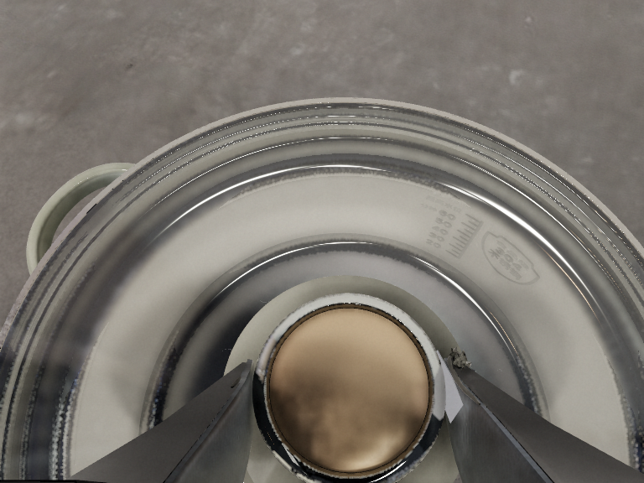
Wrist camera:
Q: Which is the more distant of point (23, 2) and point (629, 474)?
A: That's point (23, 2).
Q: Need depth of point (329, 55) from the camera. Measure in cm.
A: That's 40.2 cm.
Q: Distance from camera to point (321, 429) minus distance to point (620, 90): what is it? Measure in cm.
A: I'd say -26.9 cm.
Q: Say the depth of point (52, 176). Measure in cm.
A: Looks like 36.9 cm.
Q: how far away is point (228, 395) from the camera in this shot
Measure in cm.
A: About 10.7 cm.
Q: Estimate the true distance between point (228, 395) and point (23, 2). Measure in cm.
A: Roughly 45.7 cm in a straight line.
